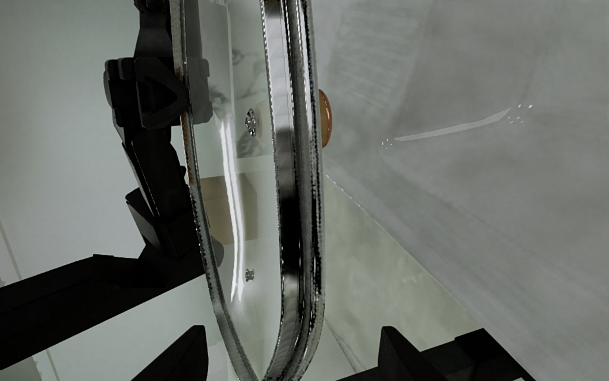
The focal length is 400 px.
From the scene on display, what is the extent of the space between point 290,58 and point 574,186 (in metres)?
0.314

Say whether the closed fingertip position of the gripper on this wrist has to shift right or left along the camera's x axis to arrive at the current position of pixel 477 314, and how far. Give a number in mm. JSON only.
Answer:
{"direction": "right", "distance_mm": 134}

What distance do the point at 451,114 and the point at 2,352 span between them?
1.916ft

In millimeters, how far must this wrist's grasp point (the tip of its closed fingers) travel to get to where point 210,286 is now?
238

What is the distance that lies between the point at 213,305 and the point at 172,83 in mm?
193

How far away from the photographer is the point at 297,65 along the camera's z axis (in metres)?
0.100

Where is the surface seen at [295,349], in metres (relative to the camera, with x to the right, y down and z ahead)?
(-0.003, 0.053, 0.133)

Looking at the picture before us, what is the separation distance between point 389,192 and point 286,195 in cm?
32.9

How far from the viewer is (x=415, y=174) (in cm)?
39.7

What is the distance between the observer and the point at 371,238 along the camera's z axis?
2.039 meters

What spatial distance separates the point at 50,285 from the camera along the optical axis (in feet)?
1.704

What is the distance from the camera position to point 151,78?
37.6 centimetres

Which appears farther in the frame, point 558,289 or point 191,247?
point 191,247

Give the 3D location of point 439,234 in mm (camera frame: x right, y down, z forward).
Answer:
(120, 39, 355)

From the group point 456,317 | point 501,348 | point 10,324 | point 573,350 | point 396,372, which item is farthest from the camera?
point 456,317

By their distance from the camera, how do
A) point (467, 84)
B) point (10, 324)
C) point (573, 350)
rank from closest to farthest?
point (573, 350) < point (467, 84) < point (10, 324)

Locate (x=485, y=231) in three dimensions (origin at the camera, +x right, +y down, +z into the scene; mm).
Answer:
(142, 32, 312)

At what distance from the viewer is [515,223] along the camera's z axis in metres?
0.304

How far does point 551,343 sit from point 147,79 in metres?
0.386

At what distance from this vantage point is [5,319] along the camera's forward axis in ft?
1.546

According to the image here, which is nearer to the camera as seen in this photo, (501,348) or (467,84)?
(467,84)

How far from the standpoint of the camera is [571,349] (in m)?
0.247

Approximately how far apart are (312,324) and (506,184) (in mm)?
291

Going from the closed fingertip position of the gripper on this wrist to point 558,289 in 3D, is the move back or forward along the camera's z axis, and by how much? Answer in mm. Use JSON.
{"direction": "forward", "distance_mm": 153}

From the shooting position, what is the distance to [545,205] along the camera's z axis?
1.027ft

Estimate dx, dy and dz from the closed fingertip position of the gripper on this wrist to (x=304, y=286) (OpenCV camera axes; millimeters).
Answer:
(3, -12, 12)

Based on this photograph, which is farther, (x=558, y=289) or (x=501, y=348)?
(x=501, y=348)
